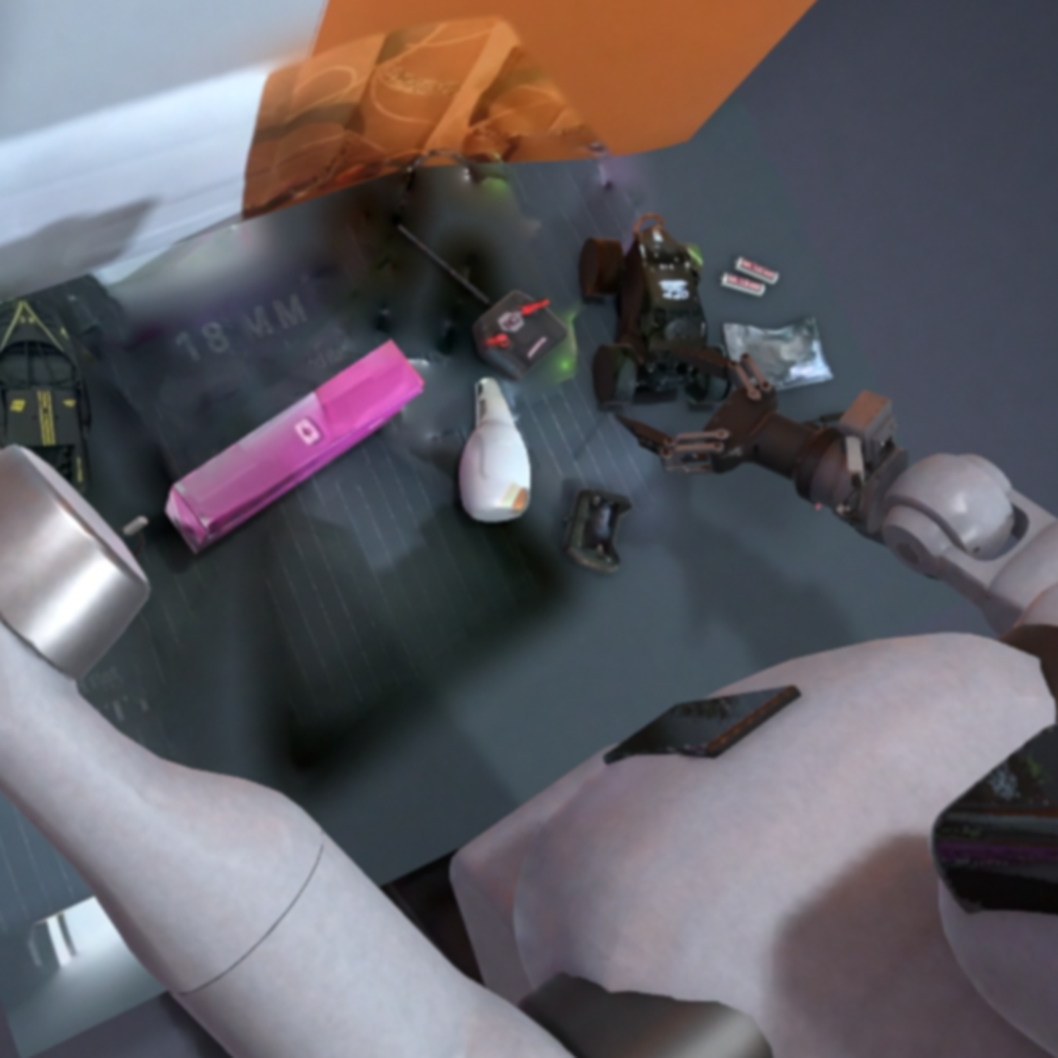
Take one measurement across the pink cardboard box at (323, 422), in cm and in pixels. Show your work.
Actual size: about 26.5 cm
Endpoints: (176, 525), (409, 363)
Size in pixels = sqrt((409 - 176)^2 + (525 - 363)^2) = 284 px
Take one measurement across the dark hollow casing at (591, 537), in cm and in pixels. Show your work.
Actual size: about 7.9 cm
Endpoints: (585, 565), (602, 490)
Size in pixels = sqrt((602 - 585)^2 + (565 - 490)^2) = 77 px
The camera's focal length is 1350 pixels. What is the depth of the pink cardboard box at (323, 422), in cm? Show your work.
Distance from the camera = focal length * actual size / size in pixels = 1350 * 26.5 / 284 = 126.0 cm
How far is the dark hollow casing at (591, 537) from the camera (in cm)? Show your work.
Distance from the camera = focal length * actual size / size in pixels = 1350 * 7.9 / 77 = 138.5 cm
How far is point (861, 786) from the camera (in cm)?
61.4
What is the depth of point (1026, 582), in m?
1.014
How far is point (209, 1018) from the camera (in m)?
0.528
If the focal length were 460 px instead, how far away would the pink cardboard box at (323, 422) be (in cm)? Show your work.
Distance from the camera = focal length * actual size / size in pixels = 460 * 26.5 / 284 = 42.9 cm
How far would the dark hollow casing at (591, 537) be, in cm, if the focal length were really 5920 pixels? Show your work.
Distance from the camera = focal length * actual size / size in pixels = 5920 * 7.9 / 77 = 607.4 cm
